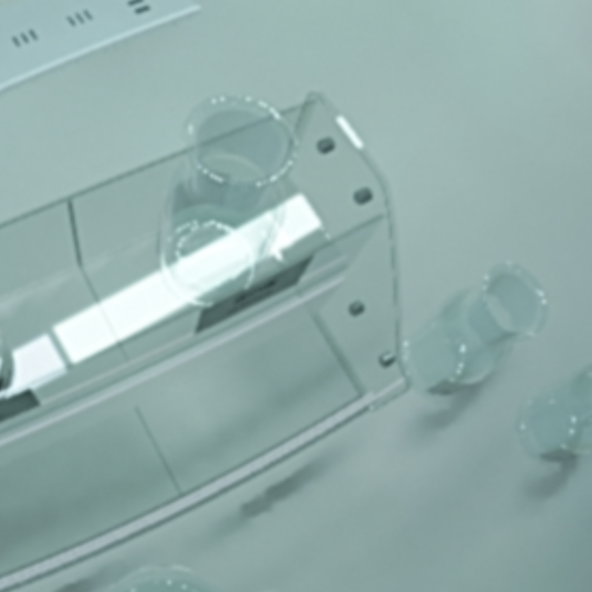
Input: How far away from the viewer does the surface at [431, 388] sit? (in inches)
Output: about 12.5 inches
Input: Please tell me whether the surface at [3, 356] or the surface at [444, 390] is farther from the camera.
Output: the surface at [444, 390]
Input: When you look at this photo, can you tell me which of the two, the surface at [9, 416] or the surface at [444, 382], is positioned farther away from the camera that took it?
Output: the surface at [444, 382]
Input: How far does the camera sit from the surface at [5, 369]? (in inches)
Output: about 7.8 inches
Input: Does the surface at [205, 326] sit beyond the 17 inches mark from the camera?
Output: nope
